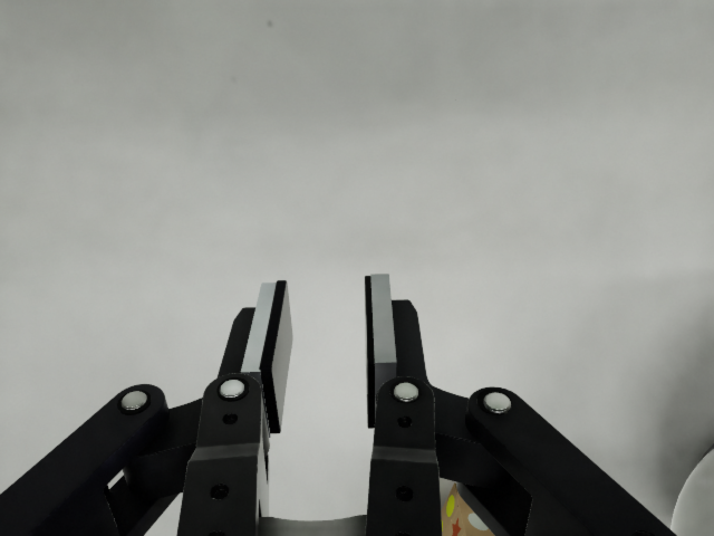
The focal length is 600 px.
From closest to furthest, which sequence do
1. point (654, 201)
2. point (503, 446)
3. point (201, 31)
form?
point (503, 446)
point (201, 31)
point (654, 201)

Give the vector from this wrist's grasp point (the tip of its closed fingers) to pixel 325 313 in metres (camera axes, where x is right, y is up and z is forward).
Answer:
(-0.009, -0.011, 0.128)

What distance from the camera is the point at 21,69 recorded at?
25.9 cm

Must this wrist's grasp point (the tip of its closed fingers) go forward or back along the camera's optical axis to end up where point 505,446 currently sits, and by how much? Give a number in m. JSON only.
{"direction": "back", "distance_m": 0.058}

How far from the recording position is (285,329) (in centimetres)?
16.0

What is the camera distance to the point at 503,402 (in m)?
0.122

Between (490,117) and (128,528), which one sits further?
(490,117)

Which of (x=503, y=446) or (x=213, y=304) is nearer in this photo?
(x=503, y=446)

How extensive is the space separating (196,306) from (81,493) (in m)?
0.194

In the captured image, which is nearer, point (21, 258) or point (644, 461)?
point (21, 258)

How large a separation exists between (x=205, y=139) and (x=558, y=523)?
0.219 meters

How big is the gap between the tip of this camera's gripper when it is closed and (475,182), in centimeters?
13.2

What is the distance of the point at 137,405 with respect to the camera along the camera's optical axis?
0.122 m

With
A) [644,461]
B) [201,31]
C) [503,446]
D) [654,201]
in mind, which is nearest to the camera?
[503,446]

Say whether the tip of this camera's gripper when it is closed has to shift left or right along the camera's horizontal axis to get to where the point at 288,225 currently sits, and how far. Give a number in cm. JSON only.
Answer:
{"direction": "left", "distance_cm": 2.5}

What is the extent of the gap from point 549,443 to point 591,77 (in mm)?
199

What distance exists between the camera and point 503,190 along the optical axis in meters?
0.280

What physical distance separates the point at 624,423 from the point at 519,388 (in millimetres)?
63

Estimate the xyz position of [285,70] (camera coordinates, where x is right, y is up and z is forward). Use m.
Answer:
(-0.031, 0.085, 0.260)

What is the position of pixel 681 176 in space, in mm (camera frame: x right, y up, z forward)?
(149, 42, 278)

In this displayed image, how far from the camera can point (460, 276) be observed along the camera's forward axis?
0.294 meters

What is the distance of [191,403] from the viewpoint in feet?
0.435

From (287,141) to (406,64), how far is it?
6.2 cm

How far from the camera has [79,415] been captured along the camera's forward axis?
319mm

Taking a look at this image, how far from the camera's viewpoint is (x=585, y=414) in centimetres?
32.3

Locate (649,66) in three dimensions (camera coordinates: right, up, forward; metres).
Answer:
(0.127, 0.087, 0.261)

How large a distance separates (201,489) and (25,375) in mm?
255
